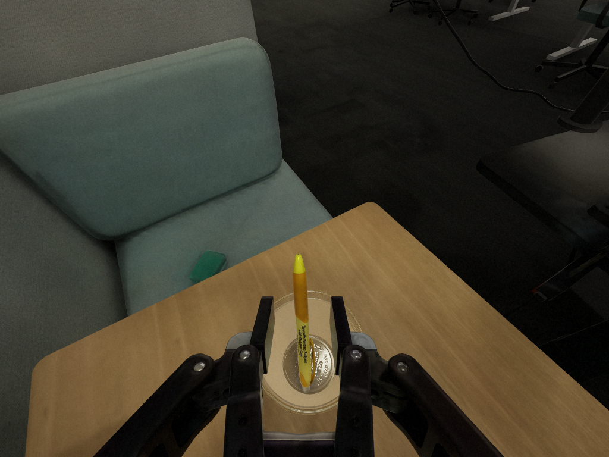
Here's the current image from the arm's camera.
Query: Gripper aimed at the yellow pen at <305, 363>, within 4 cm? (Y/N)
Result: N
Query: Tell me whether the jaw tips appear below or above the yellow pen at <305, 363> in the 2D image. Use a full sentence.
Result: The jaw tips appear above the yellow pen at <305, 363> in the 2D image.
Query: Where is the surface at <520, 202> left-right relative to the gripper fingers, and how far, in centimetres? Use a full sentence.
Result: The lateral offset of the surface at <520, 202> from the gripper fingertips is 31.3 cm to the right.
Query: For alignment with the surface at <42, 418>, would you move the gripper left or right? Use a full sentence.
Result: Aligning the TCP with the surface at <42, 418> requires a shift to the left.
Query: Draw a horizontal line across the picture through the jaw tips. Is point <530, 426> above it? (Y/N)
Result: N.
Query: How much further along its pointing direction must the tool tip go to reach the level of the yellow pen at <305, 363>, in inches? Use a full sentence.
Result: Counting only the direction the gripper points, the yellow pen at <305, 363> is ahead of the jaw tips by 1.4 in.
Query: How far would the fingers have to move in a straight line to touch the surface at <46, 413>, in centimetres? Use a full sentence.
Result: The distance separating the surface at <46, 413> from the fingertips is 29.5 cm.
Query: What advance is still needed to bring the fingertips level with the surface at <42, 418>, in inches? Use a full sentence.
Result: Measured along the approach axis, the fingertips are short of the surface at <42, 418> by 1.0 in.
